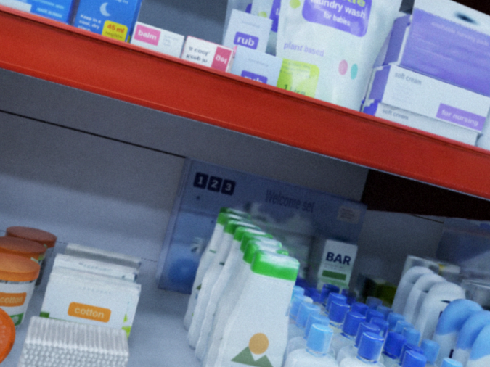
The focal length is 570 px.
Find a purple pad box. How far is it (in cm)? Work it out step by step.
Pixel: (443, 43)
Edge pixels: (437, 80), (460, 4)
Size in pixels = sqrt((460 - 437)**2 + (80 - 4)**2) = 79 px
Physical size ~ 8.2 cm
Distance from the camera = focal length * physical size / size in pixels = 570 * 8.2 / 79 = 59.2 cm
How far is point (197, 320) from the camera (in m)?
0.74
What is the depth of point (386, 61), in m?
0.62
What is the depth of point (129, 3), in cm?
51.2
